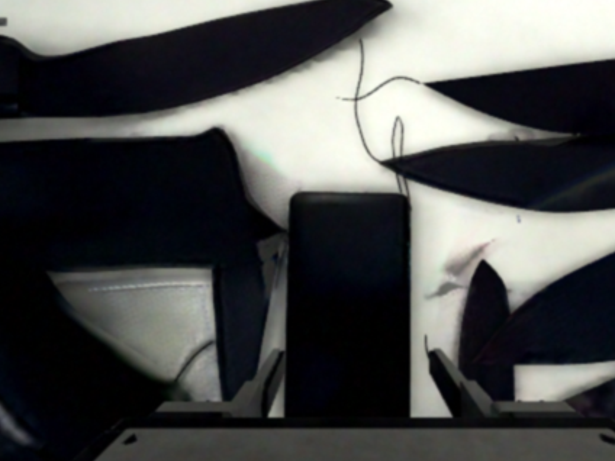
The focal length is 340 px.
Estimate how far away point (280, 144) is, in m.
0.23
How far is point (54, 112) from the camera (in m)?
0.21
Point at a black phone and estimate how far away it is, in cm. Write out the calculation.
Location: (327, 326)
Edge pixels: (286, 304), (410, 304)
Apparent size = 410 - 286 = 124 px
True size ≈ 8.1 cm
Depth = focal length × true size / apparent size = 340 × 8.1 / 124 = 22.2 cm
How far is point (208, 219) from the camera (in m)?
0.22
